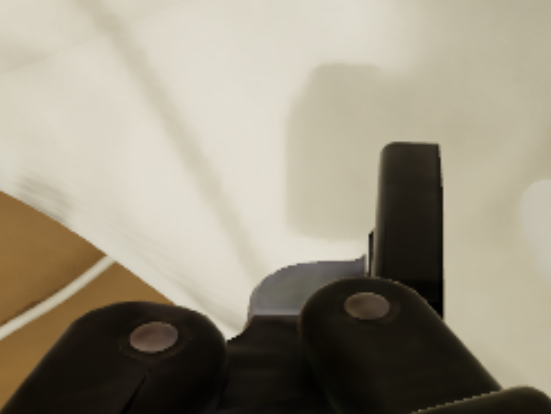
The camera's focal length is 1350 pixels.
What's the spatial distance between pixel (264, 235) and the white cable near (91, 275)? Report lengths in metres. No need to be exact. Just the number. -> 0.15
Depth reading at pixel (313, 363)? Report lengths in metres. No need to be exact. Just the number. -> 0.12
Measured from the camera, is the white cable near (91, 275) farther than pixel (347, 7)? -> yes
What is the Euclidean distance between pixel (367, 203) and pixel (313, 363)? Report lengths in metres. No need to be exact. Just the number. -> 0.18
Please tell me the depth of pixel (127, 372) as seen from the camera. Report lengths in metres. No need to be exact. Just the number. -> 0.11
